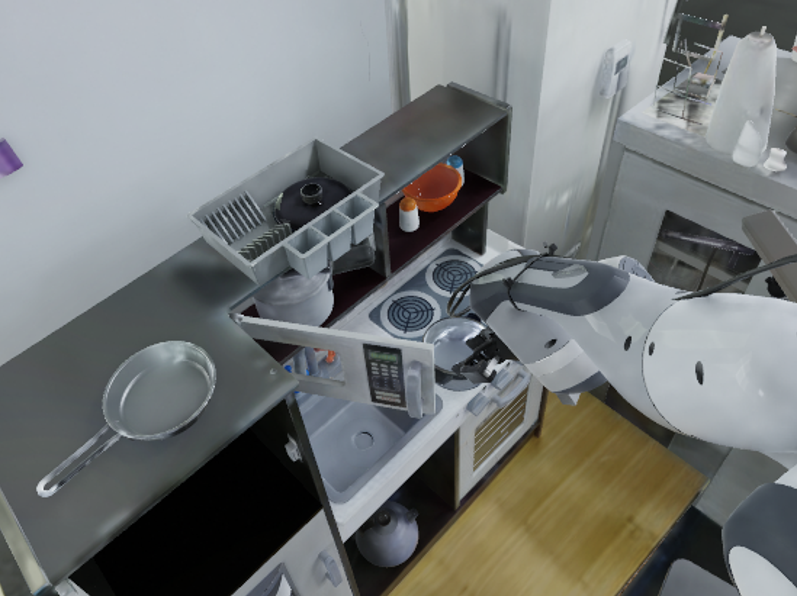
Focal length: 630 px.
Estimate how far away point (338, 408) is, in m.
1.167
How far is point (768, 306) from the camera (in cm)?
40.2
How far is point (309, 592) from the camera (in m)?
1.017
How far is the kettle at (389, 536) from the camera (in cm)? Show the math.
True size ≈ 14.0 cm
Opposite edges: (367, 559), (416, 510)
Size in the image = √((416 - 367)² + (559 - 510)²) = 69 px
Depth = focal length × true size / size in the image = 630 × 14.0 / 69 = 127.8 cm
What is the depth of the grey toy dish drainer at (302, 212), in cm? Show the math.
True size ≈ 24.1 cm
Opposite edges: (227, 259), (375, 168)
Size in the image = √((375 - 227)² + (259 - 168)²) = 174 px
Depth = focal length × true size / size in the image = 630 × 24.1 / 174 = 87.3 cm
